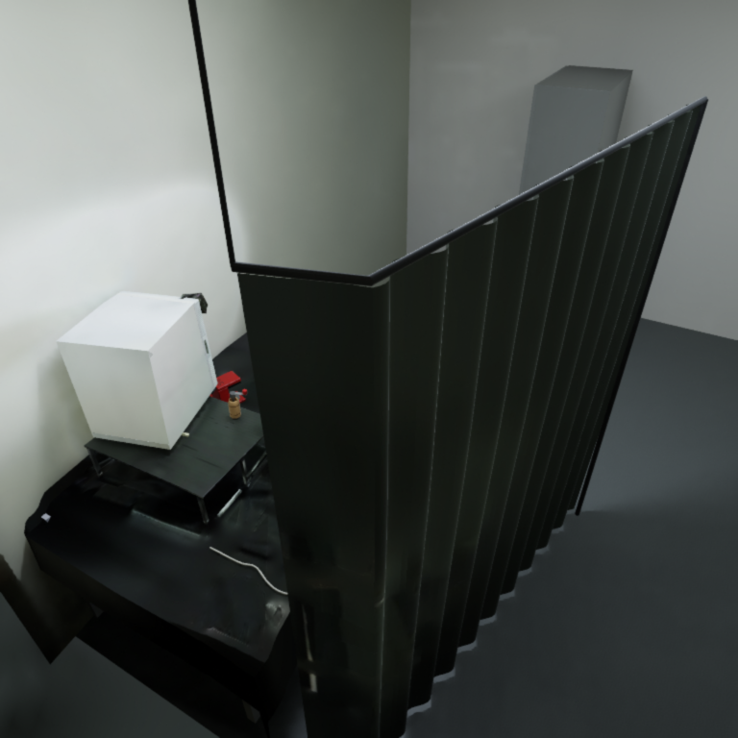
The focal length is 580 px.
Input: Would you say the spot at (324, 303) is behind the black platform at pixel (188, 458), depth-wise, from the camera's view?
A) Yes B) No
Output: B
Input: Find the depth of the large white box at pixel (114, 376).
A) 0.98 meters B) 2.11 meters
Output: B
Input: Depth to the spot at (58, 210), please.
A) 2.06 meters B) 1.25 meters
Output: A
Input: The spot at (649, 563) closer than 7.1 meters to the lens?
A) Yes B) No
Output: A
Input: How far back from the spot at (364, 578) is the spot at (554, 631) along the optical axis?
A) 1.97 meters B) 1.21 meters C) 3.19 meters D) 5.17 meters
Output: B
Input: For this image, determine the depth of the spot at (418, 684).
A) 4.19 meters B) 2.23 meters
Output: B
